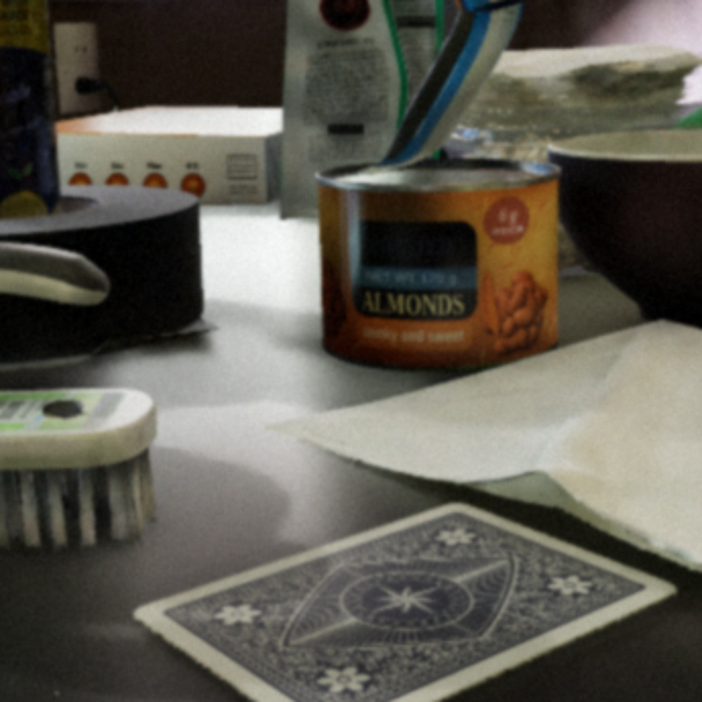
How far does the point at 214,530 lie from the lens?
28.7 centimetres

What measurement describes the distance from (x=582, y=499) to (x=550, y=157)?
0.230m

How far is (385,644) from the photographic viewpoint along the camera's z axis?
0.227 metres

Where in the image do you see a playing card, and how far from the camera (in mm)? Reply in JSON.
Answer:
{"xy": [399, 601], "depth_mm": 244}

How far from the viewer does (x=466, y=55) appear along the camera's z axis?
40.8cm

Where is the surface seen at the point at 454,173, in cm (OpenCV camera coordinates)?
(3.8, -6.5, 45.8)

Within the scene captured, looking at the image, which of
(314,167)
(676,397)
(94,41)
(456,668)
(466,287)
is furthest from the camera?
(94,41)

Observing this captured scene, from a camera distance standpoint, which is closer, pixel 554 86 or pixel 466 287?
pixel 466 287

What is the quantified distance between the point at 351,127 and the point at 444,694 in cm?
59.2

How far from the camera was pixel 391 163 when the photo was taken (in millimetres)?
430

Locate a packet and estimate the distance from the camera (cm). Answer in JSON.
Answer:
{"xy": [438, 104], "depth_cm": 41.8}

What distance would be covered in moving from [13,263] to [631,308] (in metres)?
0.299

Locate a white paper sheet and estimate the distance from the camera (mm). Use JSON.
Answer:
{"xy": [662, 460], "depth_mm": 306}

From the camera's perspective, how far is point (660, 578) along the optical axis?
257 millimetres

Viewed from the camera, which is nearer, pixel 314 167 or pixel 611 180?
pixel 611 180

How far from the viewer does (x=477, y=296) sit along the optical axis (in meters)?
0.407

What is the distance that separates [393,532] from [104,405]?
0.072m

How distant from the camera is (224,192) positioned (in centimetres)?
84.1

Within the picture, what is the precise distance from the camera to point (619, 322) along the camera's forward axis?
0.479m

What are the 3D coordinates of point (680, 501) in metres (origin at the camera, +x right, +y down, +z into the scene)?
(0.072, 0.033, 0.277)
